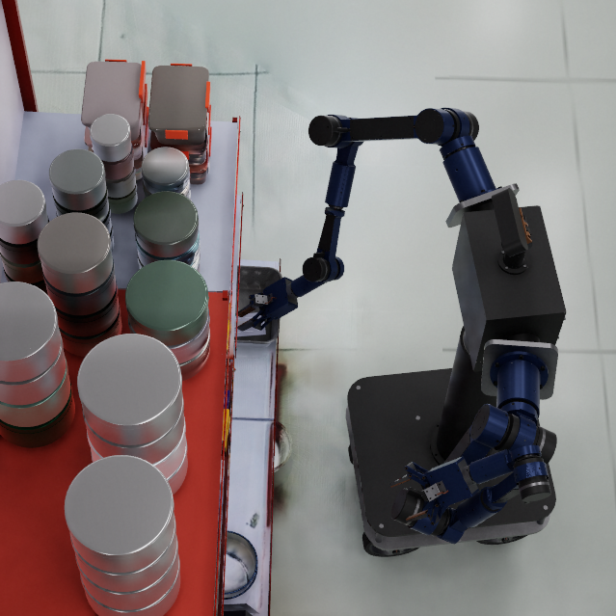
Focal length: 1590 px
(1) how much further back is the small round container at x=163, y=162 compared to the steel tin at x=134, y=522
Solution: 2.2 feet
(2) how far away is point x=5, y=401 from the camera in this shot
Solution: 10.6 feet
(3) In three-dimensional space, how far apart are the steel tin at x=134, y=522 and the small round container at x=163, y=162?
Solution: 3.2 feet
(4) How far from point x=5, y=401 is point x=119, y=55?
Solution: 8.5 feet
(5) What's the straight distance from point x=153, y=175 over to point x=78, y=57?
Solution: 7.1 feet
